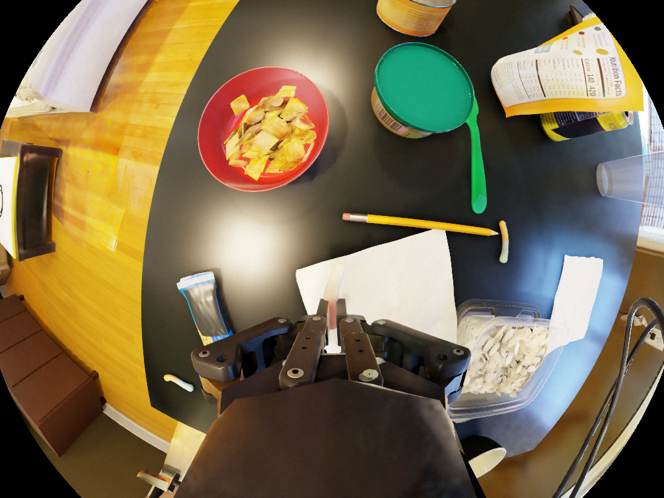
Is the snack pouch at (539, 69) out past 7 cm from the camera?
Yep.

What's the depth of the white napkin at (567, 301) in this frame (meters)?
It's about 0.265 m away.

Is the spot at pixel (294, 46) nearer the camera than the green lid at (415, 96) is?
Nope.

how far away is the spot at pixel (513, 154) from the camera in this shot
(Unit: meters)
0.230 m from the camera.

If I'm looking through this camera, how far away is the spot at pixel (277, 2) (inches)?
About 7.6 in.

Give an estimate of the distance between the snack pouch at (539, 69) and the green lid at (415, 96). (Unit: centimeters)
Best guess: 15.7 cm.

